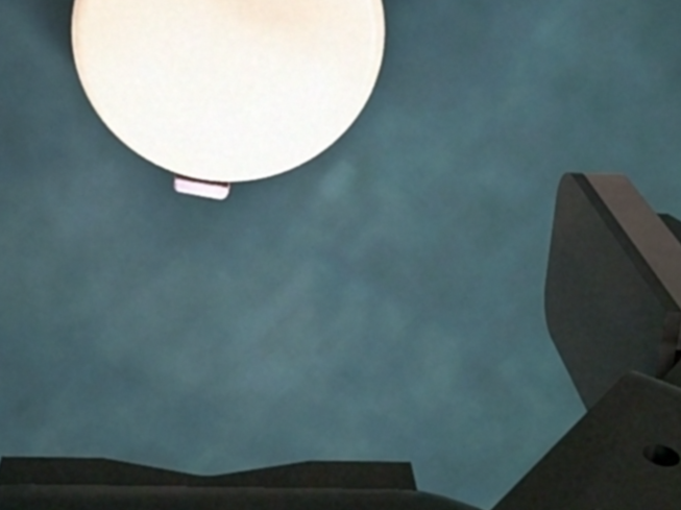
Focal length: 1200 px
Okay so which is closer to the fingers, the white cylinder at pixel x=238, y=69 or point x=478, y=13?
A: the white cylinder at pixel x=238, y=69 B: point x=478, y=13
A
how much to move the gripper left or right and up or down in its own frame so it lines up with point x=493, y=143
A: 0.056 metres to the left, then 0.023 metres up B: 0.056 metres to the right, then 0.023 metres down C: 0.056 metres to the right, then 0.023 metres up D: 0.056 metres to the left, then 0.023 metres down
B
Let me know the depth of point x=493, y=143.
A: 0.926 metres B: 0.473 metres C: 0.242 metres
C
